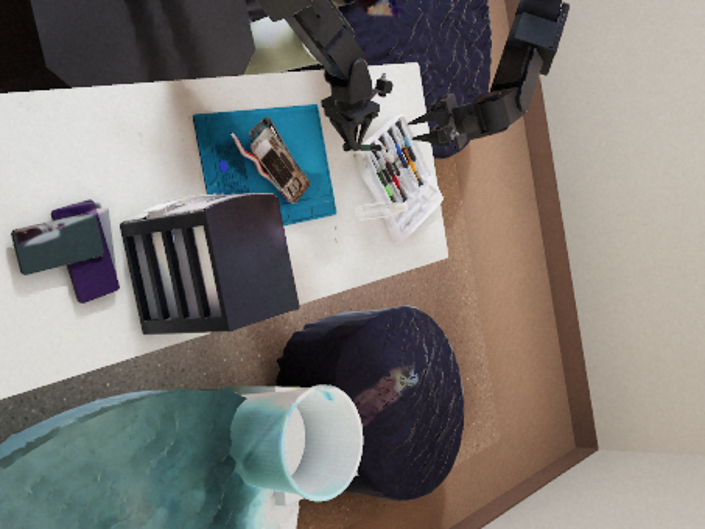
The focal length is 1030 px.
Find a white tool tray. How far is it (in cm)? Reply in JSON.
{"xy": [408, 223], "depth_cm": 228.1}
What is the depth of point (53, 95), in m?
1.641
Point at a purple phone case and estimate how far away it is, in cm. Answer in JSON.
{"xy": [81, 274], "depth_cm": 163.6}
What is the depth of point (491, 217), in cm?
382.2
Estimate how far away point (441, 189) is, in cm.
359.8
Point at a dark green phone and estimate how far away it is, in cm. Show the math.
Pixel: (56, 245)
Opposite edges: (52, 220), (63, 265)
Apparent size = sqrt((63 - 52)^2 + (265 - 220)^2) = 46 px
Real size ≈ 7.2 cm
Distance from the camera = focal length * real size / apparent size = 1030 * 7.2 / 46 = 161.2 cm
